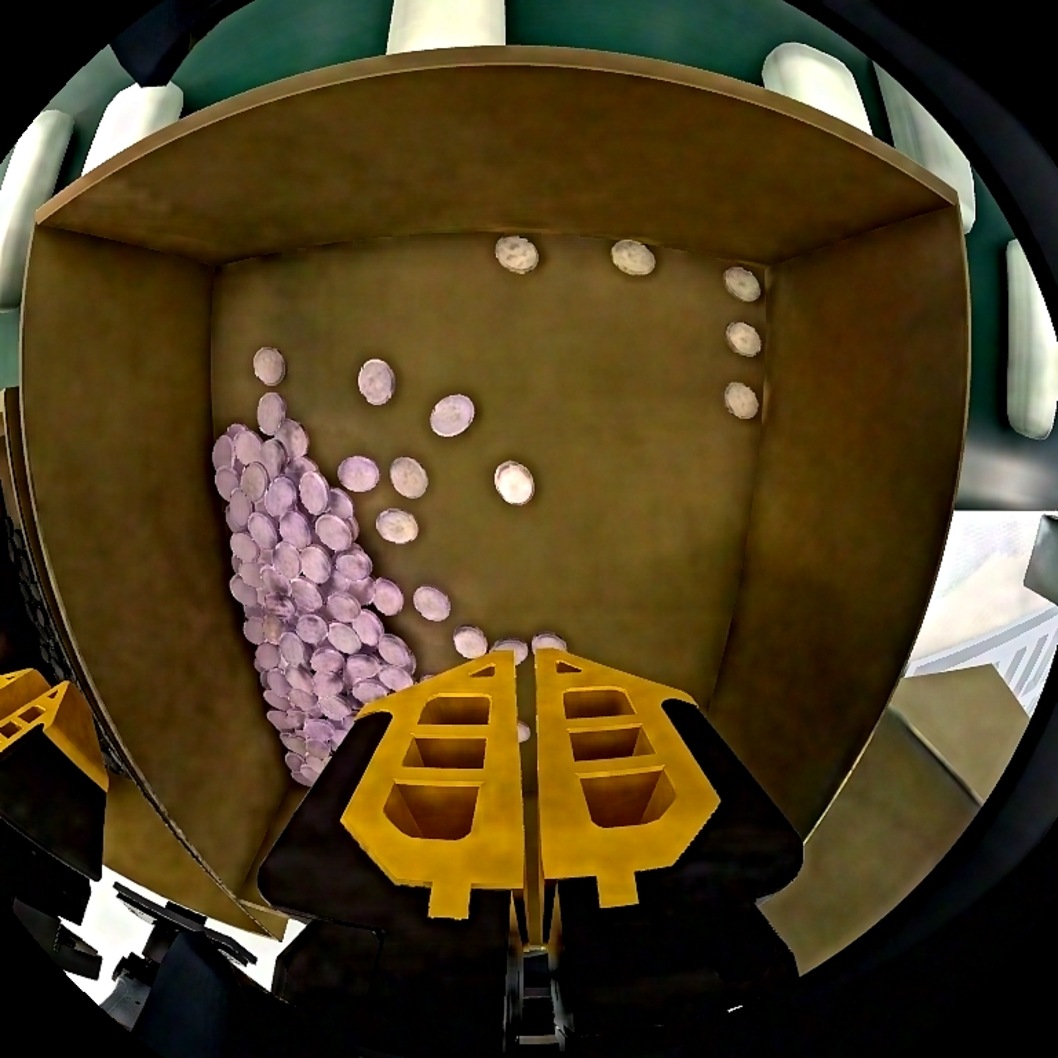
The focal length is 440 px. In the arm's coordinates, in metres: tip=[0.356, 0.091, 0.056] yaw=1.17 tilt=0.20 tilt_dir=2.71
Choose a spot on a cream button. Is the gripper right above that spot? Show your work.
Cream button: at (642, 259)
Where the gripper would land: (521, 586)
Error right in the image: about 0.034 m
Error up in the image: about 0.095 m
Image right, in the arm's axes = (cos(yaw), sin(yaw)) = (cos(1.17), sin(1.17)) = (0.390, 0.921)
Image up, in the arm's axes = (-sin(yaw), cos(yaw)) = (-0.921, 0.390)
Move = error right * image right + error up * image up = 0.034 * (0.390, 0.921) + 0.095 * (-0.921, 0.390) = (-0.074, 0.068) m
Goal = tip + move = (0.356, 0.091) + (-0.074, 0.068) = (0.282, 0.159) m
Length of the move = sqrt((-0.074)^2 + 0.068^2) = 0.100 m
Lined up (within 0.02 m)? 0.100 >= 0.02, so no
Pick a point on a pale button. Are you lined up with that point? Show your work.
Pale button: at (448, 420)
Where the gripper would land: (521, 586)
Error right in the image: about -0.019 m
Error up in the image: about 0.050 m
Image right, in the arm's axes = (cos(yaw), sin(yaw)) = (cos(1.17), sin(1.17)) = (0.390, 0.921)
Image up, in the arm's axes = (-sin(yaw), cos(yaw)) = (-0.921, 0.390)
Move = error right * image right + error up * image up = -0.019 * (0.390, 0.921) + 0.050 * (-0.921, 0.390) = (-0.053, 0.002) m
Goal = tip + move = (0.356, 0.091) + (-0.053, 0.002) = (0.303, 0.093) m
Length of the move = sqrt((-0.053)^2 + 0.002^2) = 0.053 m
Lined up (within 0.02 m)? 0.053 >= 0.02, so no
